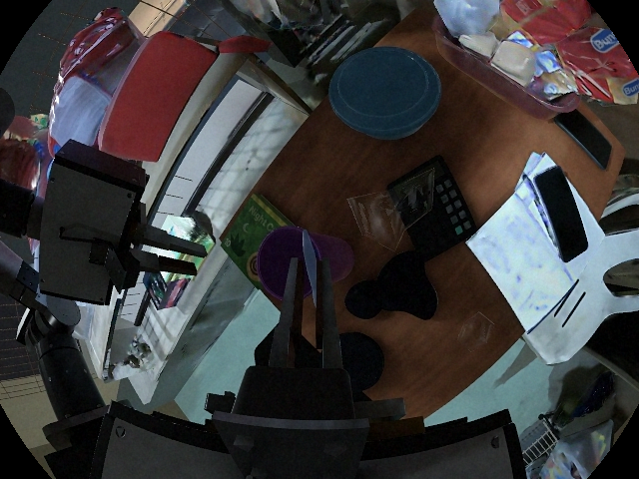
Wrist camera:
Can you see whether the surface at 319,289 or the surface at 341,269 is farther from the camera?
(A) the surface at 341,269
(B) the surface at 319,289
A
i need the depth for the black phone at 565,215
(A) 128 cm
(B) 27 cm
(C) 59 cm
B
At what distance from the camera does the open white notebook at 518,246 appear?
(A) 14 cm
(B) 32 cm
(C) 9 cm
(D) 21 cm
B
